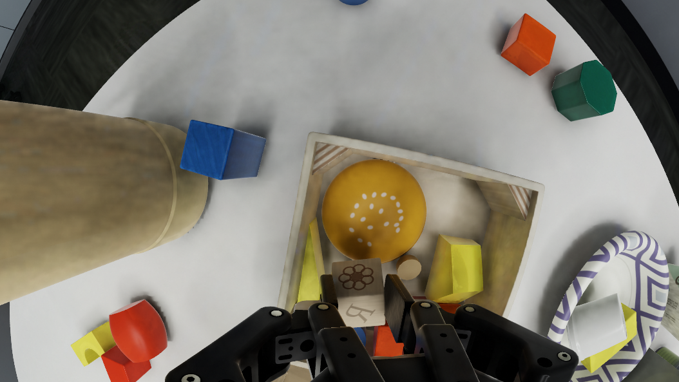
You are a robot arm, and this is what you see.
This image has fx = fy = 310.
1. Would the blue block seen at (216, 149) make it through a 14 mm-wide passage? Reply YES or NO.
NO
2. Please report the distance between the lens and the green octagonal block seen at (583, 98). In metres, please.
0.134
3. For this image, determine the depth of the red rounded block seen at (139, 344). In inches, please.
8.7
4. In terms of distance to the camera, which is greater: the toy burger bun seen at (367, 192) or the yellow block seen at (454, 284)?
toy burger bun
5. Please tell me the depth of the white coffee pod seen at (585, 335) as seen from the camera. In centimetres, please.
13.9
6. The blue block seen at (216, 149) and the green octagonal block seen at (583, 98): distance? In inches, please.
9.3
